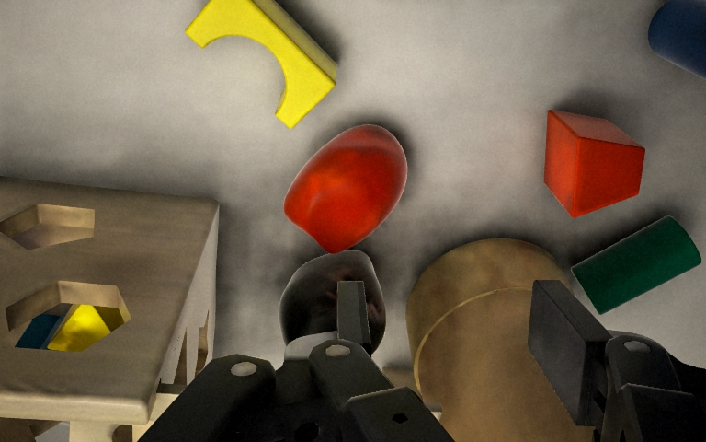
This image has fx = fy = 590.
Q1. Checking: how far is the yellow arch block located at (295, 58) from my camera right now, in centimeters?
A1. 24.8 centimeters

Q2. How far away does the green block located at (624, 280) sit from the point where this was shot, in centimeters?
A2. 31.5 centimeters

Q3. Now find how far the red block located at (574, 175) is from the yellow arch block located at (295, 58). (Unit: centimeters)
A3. 13.6 centimeters

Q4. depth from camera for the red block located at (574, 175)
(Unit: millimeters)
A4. 272 millimeters

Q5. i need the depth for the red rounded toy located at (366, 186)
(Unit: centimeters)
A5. 26.5 centimeters

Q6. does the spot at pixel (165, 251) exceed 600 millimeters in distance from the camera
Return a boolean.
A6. false

